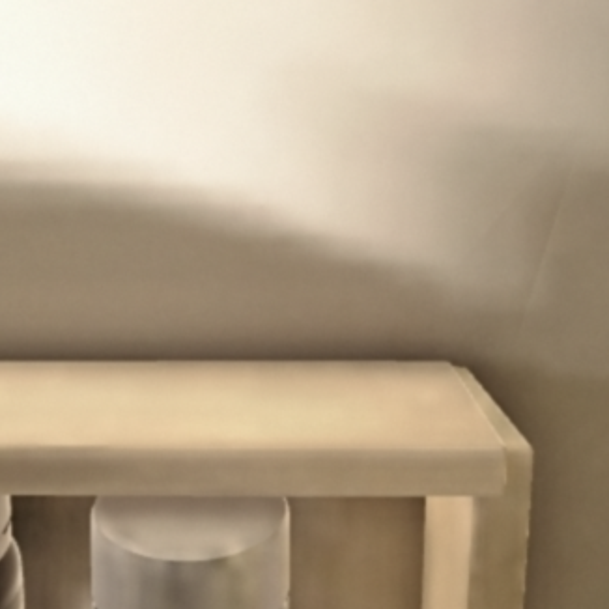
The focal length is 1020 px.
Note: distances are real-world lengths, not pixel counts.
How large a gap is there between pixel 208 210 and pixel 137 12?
0.086 ft

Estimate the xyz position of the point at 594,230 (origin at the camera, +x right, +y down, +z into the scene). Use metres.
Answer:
(0.037, -0.010, 0.132)

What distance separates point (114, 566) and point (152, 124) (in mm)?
52

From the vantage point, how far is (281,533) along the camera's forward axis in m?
0.11

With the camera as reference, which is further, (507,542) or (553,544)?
(553,544)

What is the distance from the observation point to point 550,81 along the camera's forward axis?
0.12 m

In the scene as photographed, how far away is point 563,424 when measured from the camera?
0.14 metres

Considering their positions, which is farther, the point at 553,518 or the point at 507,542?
the point at 553,518

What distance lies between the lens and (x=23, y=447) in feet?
0.35

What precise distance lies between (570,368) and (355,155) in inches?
1.61

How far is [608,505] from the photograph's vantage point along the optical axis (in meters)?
0.15

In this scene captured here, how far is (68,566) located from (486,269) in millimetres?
70

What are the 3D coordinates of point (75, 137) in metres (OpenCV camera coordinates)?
(-0.029, -0.021, 0.125)

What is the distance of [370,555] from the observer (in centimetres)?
14.5

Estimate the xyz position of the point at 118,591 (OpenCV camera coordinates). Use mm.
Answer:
(-19, 29, 107)

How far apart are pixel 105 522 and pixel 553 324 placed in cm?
6.3

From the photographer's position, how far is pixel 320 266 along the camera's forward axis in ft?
0.43

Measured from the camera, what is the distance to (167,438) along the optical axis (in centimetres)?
11.0

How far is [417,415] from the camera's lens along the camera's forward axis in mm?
117
